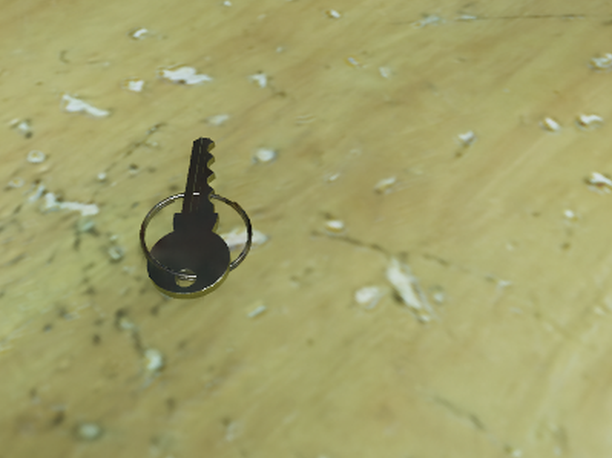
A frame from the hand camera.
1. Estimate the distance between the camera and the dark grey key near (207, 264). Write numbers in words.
six inches
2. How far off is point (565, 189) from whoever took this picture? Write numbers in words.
seven inches
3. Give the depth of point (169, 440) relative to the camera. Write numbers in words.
five inches
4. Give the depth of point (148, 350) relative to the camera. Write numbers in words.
five inches
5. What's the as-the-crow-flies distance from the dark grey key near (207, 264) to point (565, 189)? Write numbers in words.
three inches
